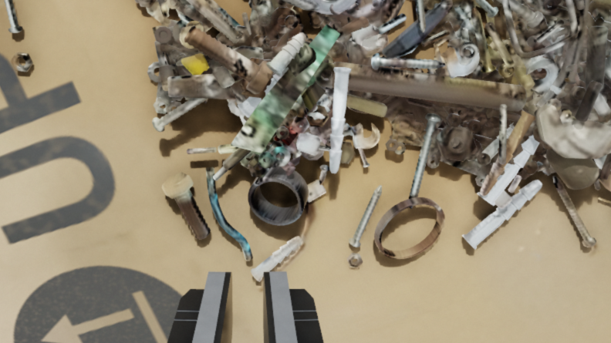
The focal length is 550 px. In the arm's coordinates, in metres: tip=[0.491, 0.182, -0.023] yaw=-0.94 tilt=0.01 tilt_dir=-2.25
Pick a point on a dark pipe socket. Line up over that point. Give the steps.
Dark pipe socket: at (264, 210)
Going straight down, the gripper lands at: (249, 209)
Offset right in the image ≈ 0.005 m
Offset up in the image ≈ 0.002 m
Image right, in the arm's axes = (cos(yaw), sin(yaw)) = (cos(-0.94), sin(-0.94)) = (0.590, -0.808)
Image up, in the arm's axes = (-sin(yaw), cos(yaw)) = (0.808, 0.590)
Move = offset right · image right + offset up · image up = 0.005 · (0.590, -0.808) + 0.002 · (0.808, 0.590) = (0.005, -0.003) m
Target = tip + move = (0.491, 0.182) + (0.005, -0.003) = (0.496, 0.179) m
Length of the move = √(0.005² + (-0.003)²) = 0.006 m
Lined up before the move (within 0.02 m)? 0.006 < 0.02, so yes
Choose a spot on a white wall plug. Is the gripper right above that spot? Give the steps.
White wall plug: at (339, 108)
Going straight down, the gripper lands at: (249, 209)
Offset right in the image ≈ 0.033 m
Offset up in the image ≈ 0.048 m
Image right, in the arm's axes = (cos(yaw), sin(yaw)) = (cos(-0.94), sin(-0.94)) = (0.590, -0.808)
Image up, in the arm's axes = (-sin(yaw), cos(yaw)) = (0.808, 0.590)
Move = offset right · image right + offset up · image up = 0.033 · (0.590, -0.808) + 0.048 · (0.808, 0.590) = (0.058, 0.002) m
Target = tip + move = (0.491, 0.182) + (0.058, 0.002) = (0.549, 0.184) m
Length of the move = √(0.058² + 0.002²) = 0.058 m
Lined up (within 0.02 m)? 0.058 ≥ 0.02, so no
